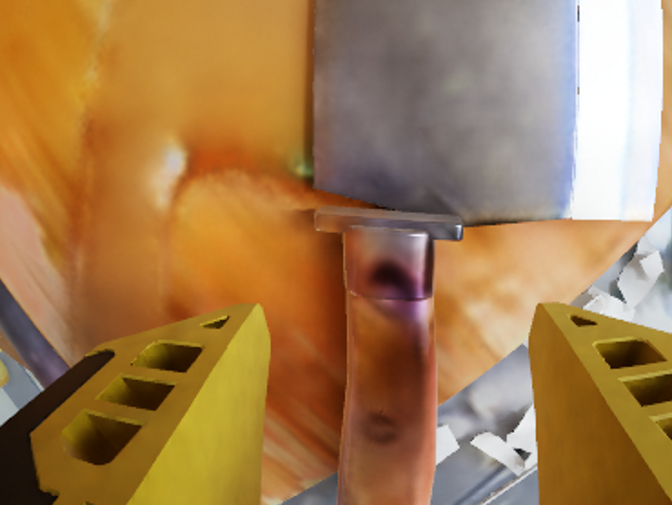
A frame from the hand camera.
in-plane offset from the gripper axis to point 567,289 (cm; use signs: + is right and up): (4.8, -1.3)
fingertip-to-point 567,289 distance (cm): 5.4
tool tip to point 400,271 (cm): 1.1
